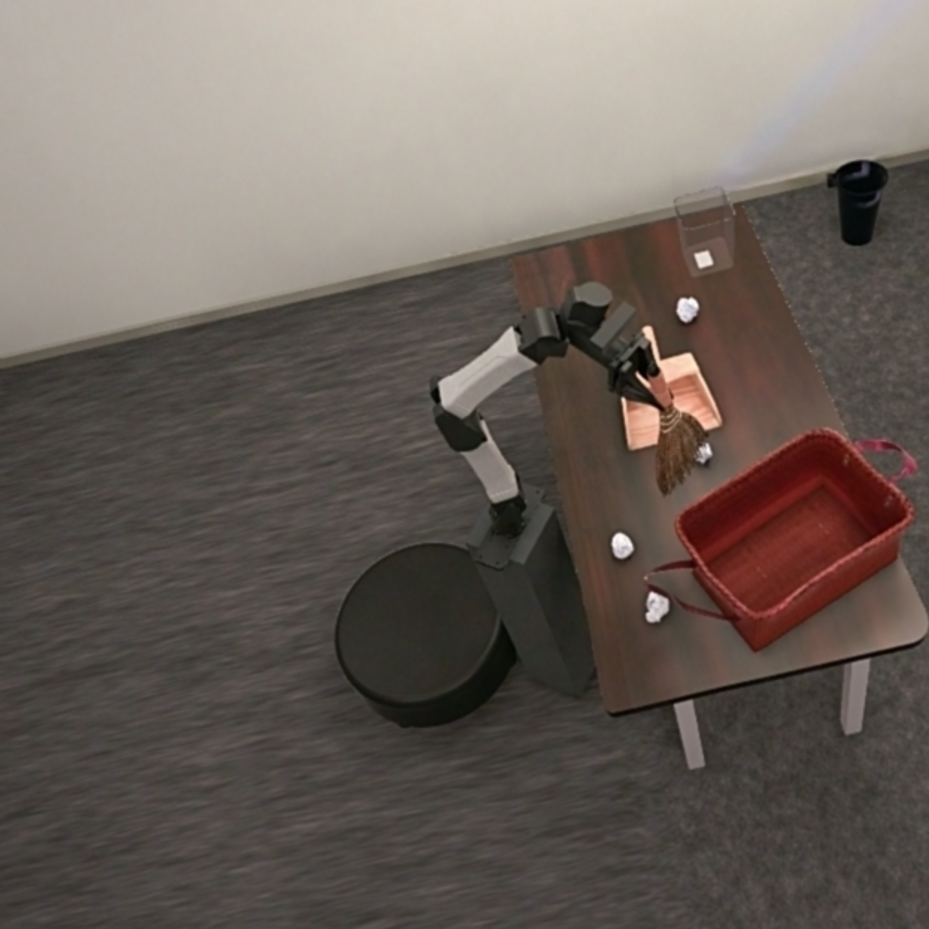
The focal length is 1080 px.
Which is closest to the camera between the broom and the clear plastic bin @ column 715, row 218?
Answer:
The broom
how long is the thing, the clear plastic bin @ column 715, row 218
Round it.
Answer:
0.2 meters
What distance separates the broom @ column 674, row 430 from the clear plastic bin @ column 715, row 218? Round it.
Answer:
0.9 meters
